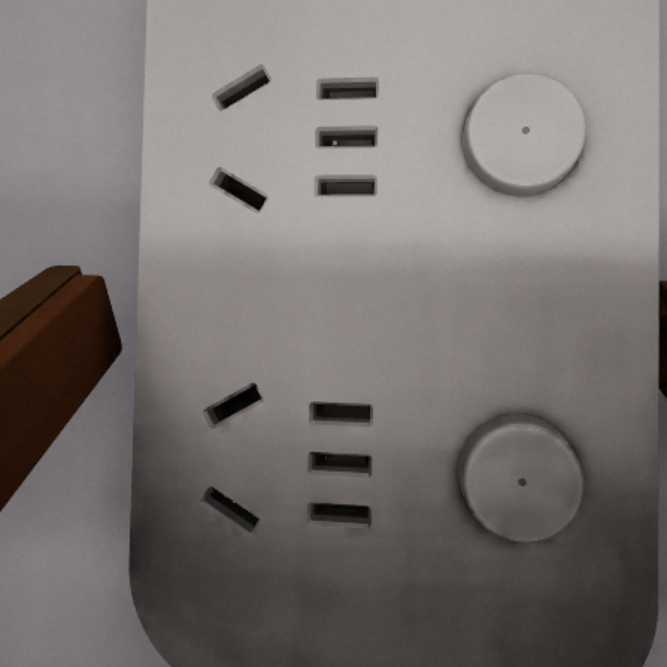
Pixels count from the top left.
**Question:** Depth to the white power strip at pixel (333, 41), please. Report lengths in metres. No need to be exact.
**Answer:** 0.06

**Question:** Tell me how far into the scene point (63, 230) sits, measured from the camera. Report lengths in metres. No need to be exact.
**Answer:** 0.10

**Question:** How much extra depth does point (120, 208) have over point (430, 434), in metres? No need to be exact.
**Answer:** 0.04

